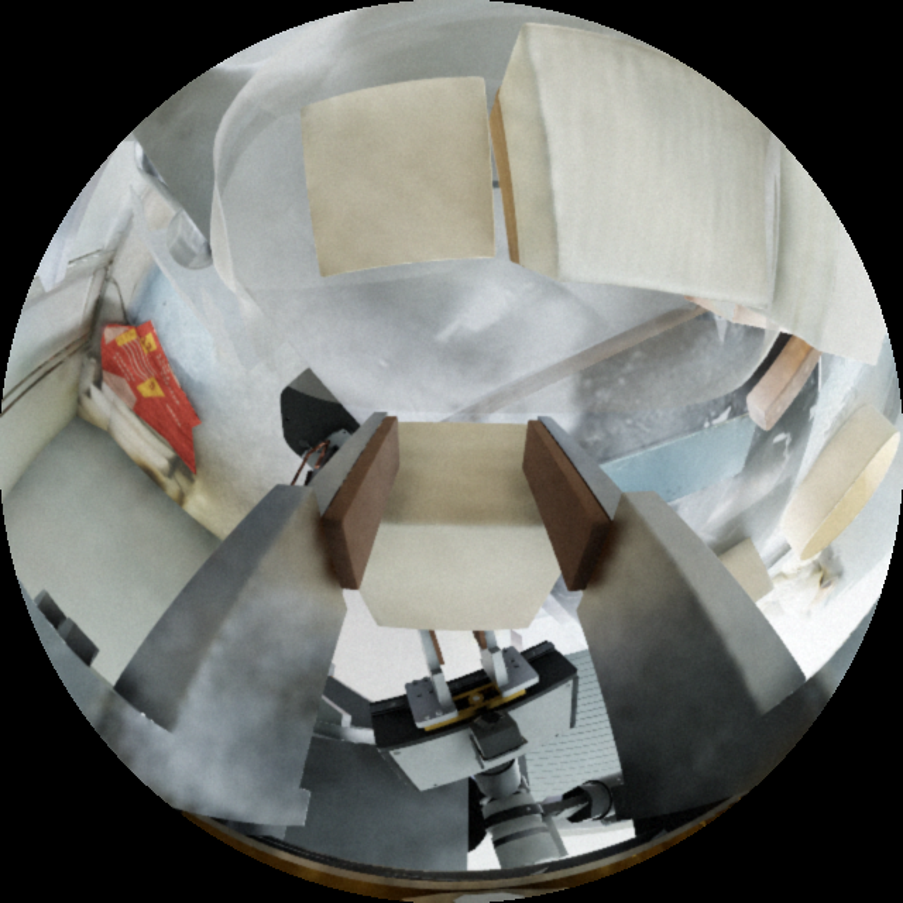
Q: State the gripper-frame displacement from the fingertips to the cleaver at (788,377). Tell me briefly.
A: The fingertips need to go 8.8 inches to the right, 1.2 inches up and 2.0 inches forward.
